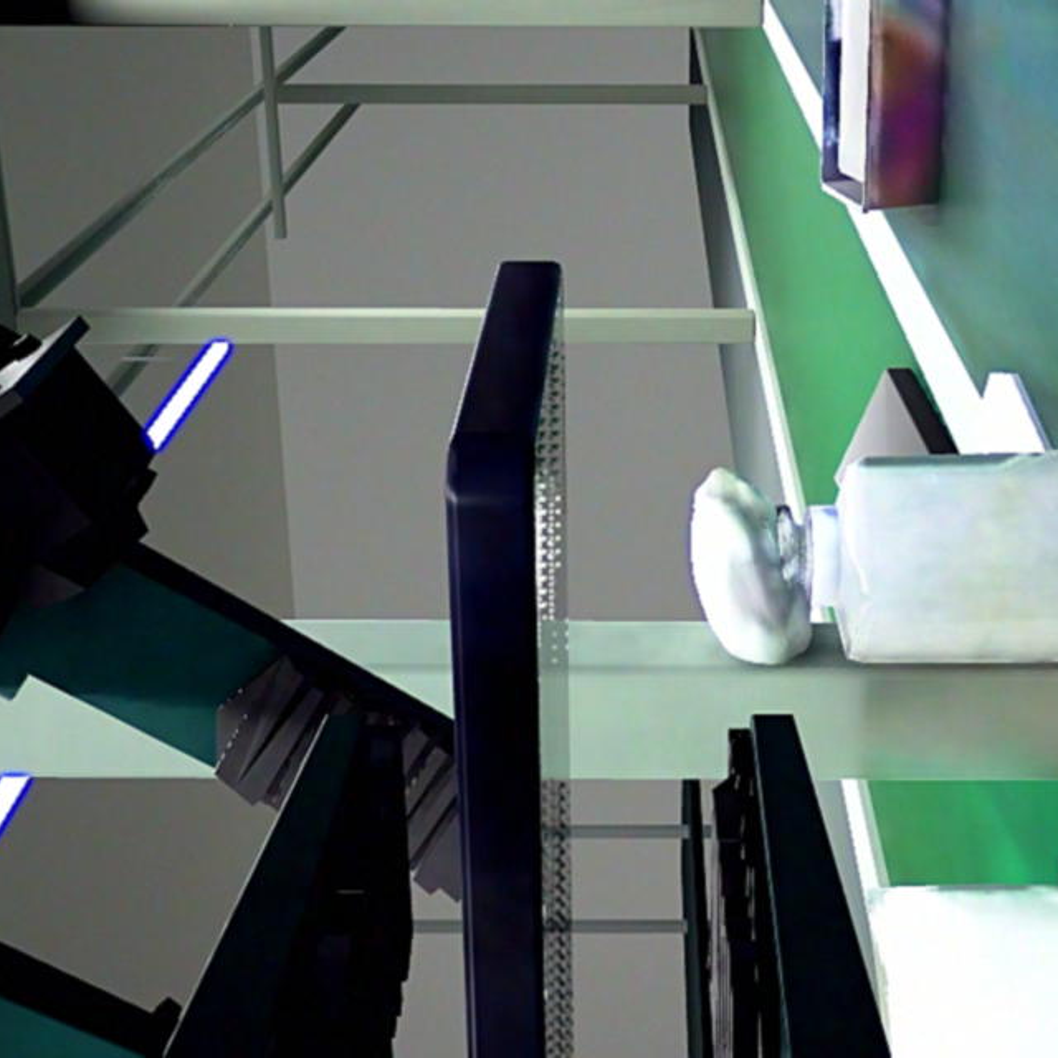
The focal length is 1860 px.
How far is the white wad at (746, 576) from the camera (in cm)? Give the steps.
Real span ≈ 7.9 cm
Opposite edges: (708, 477), (779, 662)
Span in the image = √((779 − 708)² + (662 − 477)²) = 198 px
Depth = focal length × real span / span in the image = 1860 × 7.9 / 198 = 74.2 cm
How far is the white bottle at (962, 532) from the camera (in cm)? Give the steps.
Real span ≈ 8.4 cm
Opposite edges: (958, 454), (969, 662)
Span in the image = √((969 − 958)² + (662 − 454)²) = 208 px
Depth = focal length × real span / span in the image = 1860 × 8.4 / 208 = 75.1 cm
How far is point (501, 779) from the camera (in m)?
0.19
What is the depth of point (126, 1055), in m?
0.19
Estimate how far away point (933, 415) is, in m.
1.27
